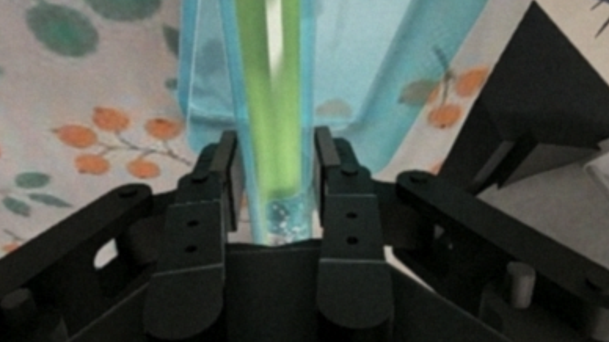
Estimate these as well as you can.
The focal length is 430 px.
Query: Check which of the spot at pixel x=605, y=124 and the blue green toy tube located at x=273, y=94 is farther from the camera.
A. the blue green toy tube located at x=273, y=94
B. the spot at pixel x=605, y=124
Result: B
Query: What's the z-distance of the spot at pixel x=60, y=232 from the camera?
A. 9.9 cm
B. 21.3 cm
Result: A
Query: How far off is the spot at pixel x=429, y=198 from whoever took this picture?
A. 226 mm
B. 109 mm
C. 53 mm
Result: B
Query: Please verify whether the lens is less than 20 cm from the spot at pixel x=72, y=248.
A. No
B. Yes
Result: B
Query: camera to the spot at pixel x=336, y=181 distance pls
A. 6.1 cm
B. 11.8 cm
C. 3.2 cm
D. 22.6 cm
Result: B
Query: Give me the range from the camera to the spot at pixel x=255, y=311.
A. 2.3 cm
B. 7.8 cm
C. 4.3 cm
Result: B
